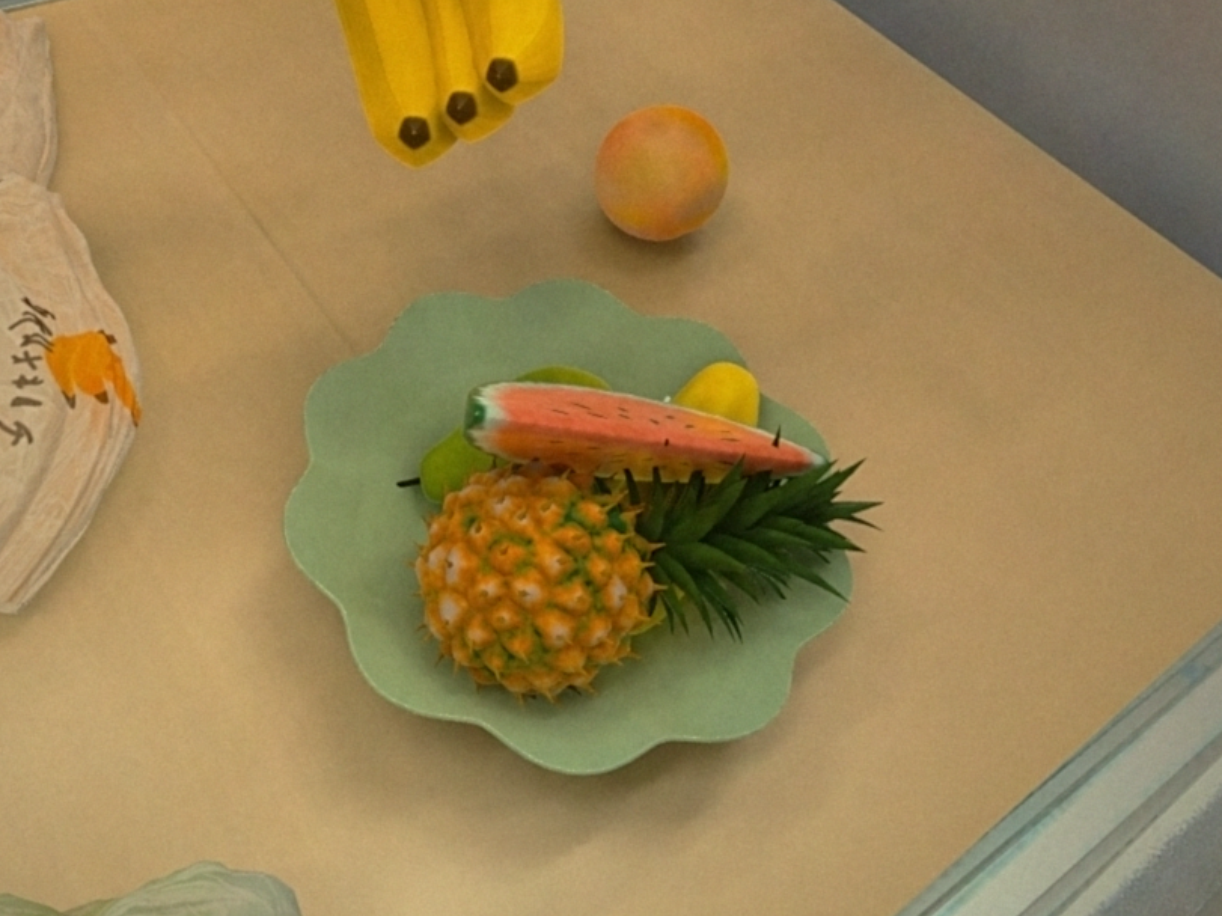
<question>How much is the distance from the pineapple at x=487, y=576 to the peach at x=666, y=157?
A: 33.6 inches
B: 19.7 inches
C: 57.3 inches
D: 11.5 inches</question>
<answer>D</answer>
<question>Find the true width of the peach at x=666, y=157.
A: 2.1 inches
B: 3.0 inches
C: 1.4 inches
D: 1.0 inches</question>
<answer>B</answer>
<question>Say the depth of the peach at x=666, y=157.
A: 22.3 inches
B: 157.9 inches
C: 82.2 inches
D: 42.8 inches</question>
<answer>A</answer>
